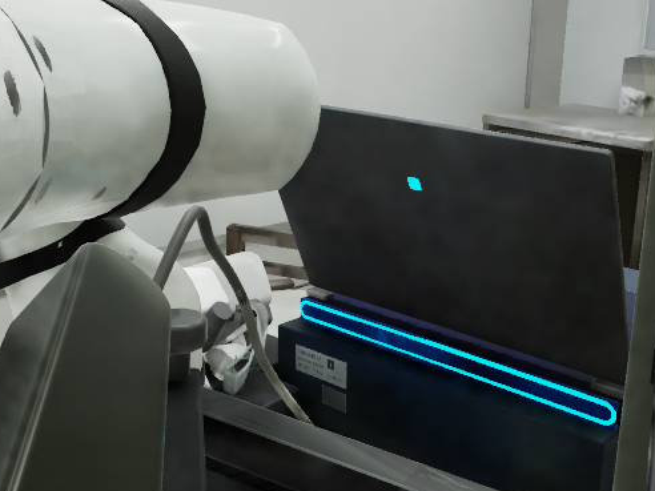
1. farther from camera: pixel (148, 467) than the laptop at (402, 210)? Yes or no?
no
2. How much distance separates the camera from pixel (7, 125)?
30.9 cm
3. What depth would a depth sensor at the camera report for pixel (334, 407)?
96.9 cm
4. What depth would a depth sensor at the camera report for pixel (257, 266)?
104.9 cm
